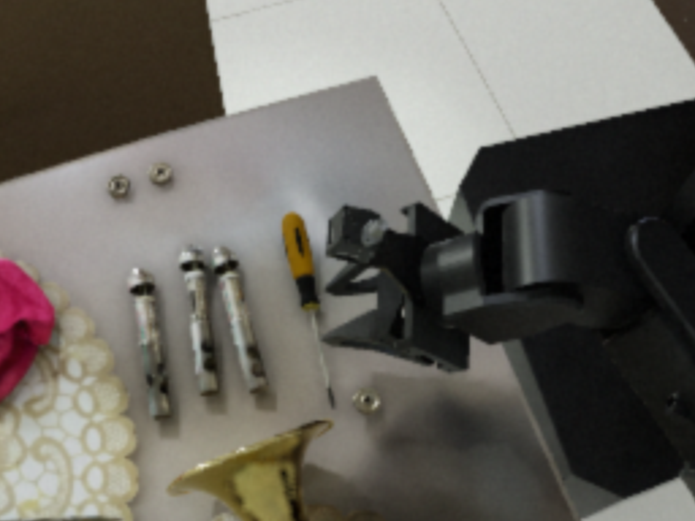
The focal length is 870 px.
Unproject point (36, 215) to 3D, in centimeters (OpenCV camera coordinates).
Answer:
(-27.0, -3.8, 71.9)

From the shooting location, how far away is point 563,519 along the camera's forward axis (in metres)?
0.630

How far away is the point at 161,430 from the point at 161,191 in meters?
0.209

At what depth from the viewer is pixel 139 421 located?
64.9 centimetres

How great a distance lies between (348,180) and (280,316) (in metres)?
0.138

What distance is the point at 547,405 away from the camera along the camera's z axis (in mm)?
1217

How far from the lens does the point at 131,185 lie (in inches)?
28.93

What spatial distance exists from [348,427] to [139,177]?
0.283m

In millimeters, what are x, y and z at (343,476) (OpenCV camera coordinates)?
(-4, 163, 639)

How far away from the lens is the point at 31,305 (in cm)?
65.4

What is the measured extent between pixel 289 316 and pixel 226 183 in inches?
5.28

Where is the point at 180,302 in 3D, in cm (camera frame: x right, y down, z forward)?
(-13.5, 3.4, 69.2)

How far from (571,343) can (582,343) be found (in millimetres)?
17

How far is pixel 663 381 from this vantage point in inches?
20.14

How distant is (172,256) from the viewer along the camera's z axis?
709mm

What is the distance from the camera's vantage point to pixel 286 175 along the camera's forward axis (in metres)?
0.746

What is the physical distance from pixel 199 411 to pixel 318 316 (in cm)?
12.2

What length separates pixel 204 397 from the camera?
2.165ft
